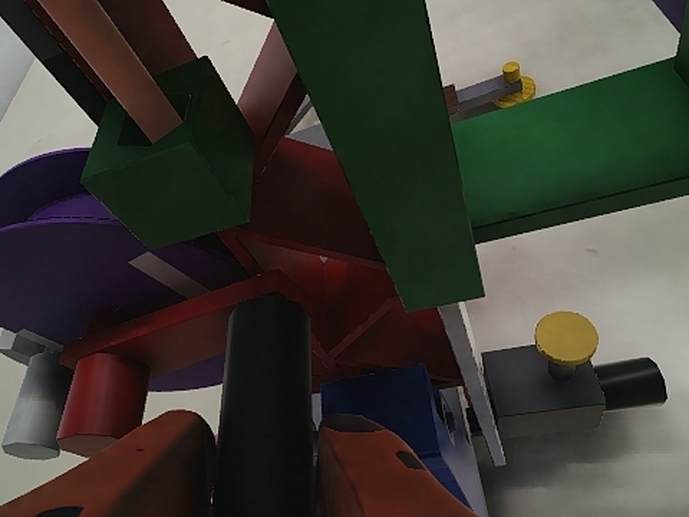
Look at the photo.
<question>Give me the range from the camera to the black block at (534, 381).</question>
<answer>~181 mm</answer>
<question>What depth would a depth sensor at the camera report for the stick at (142, 91)?</question>
<answer>~55 mm</answer>
<question>Let me know the depth of the surface at (172, 352).</question>
<answer>~105 mm</answer>
<question>Which one's further back, the black handle at (244, 455) or the surface at (155, 276)?</question>
<answer>The surface at (155, 276)</answer>
<question>If I drew a straight line from the stick at (142, 91) to the surface at (221, 477), how long would it be?</question>
<answer>~54 mm</answer>
<question>which is nearer, the surface at (599, 282) or the surface at (462, 152)</question>
<answer>The surface at (462, 152)</answer>
